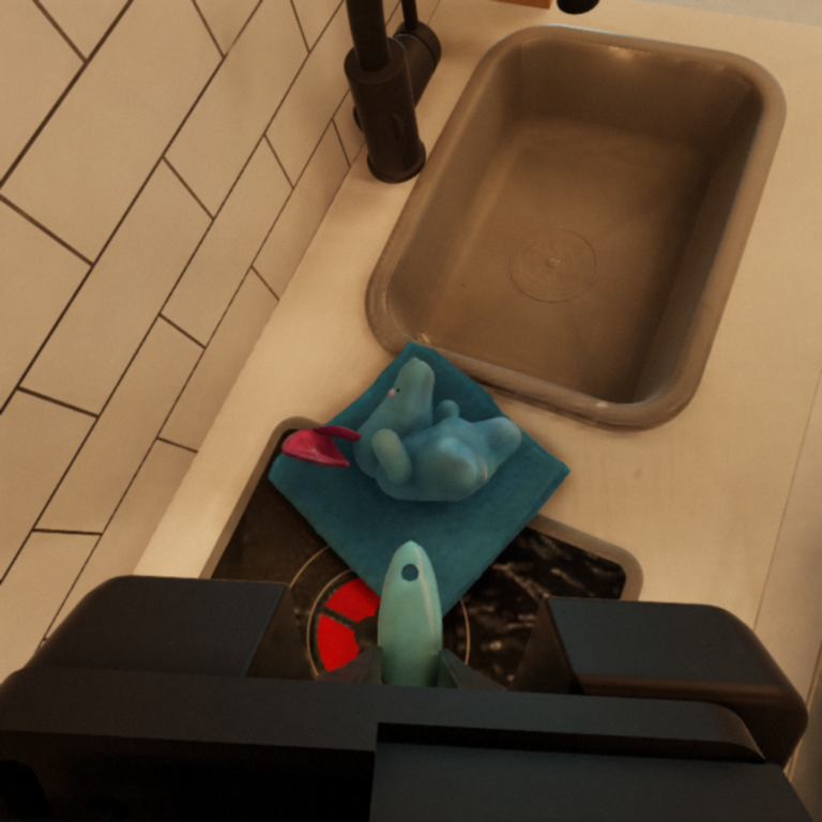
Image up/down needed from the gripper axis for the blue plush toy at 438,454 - up
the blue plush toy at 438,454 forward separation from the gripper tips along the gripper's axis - 63 mm
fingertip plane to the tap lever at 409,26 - 219 mm
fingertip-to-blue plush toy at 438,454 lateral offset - 9 mm to the right
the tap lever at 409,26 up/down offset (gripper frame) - 211 mm up
